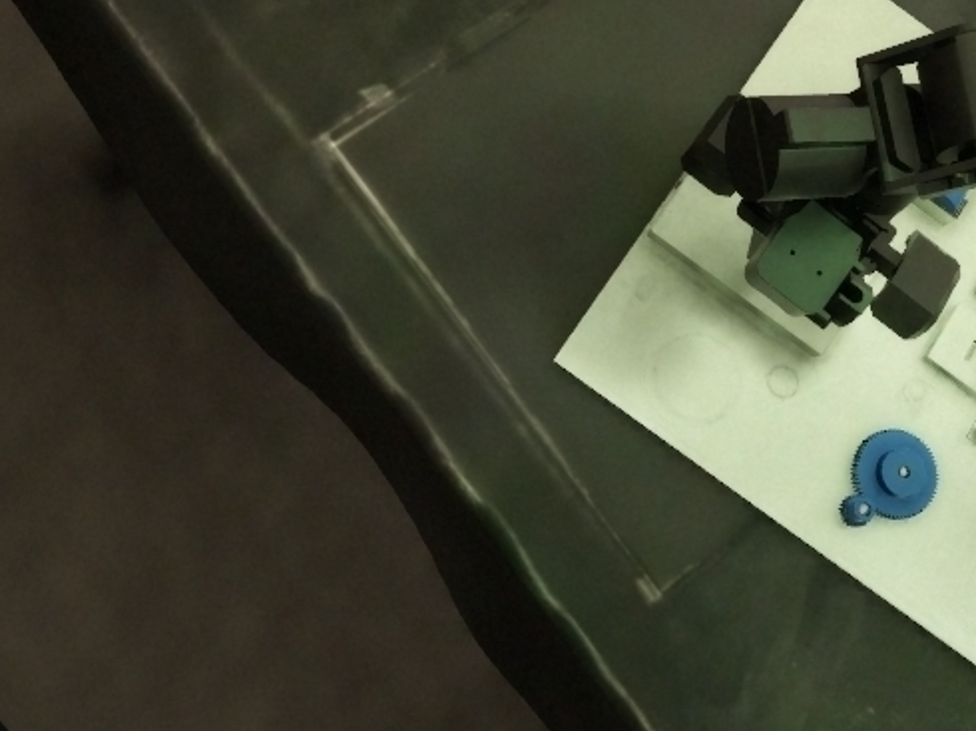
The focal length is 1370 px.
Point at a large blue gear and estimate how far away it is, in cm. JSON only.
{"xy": [885, 479], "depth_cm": 94.2}
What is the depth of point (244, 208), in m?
0.919
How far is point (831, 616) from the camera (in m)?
0.940
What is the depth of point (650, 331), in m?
0.951
